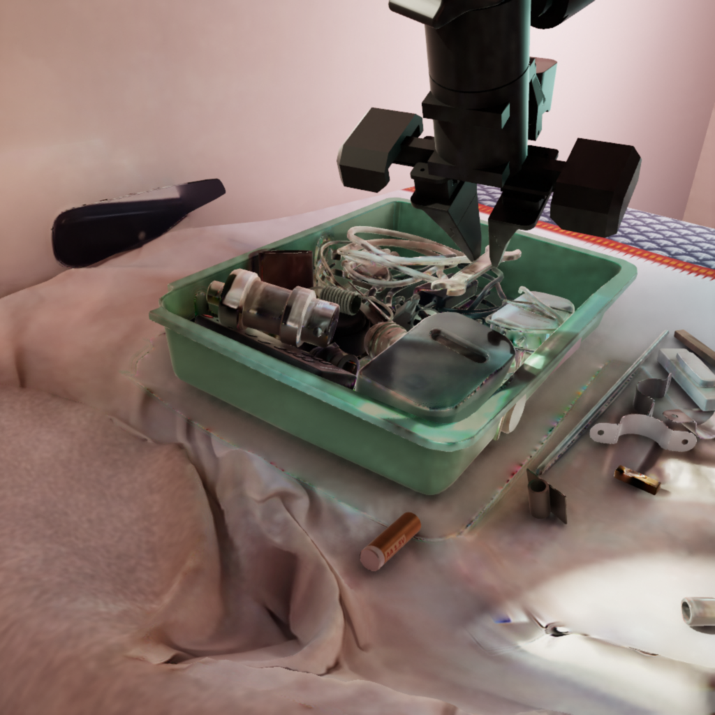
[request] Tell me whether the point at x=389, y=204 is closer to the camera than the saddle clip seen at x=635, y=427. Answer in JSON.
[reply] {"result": false}
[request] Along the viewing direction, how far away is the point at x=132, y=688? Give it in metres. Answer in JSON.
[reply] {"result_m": 0.283}
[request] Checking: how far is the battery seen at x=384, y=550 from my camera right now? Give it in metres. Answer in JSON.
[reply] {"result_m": 0.416}
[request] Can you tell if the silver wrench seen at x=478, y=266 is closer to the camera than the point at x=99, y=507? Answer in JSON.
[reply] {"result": false}
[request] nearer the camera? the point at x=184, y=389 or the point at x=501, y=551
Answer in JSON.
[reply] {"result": "point at x=501, y=551"}
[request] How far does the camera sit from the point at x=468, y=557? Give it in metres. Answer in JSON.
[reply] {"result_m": 0.440}
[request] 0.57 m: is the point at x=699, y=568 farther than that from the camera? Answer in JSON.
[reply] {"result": false}
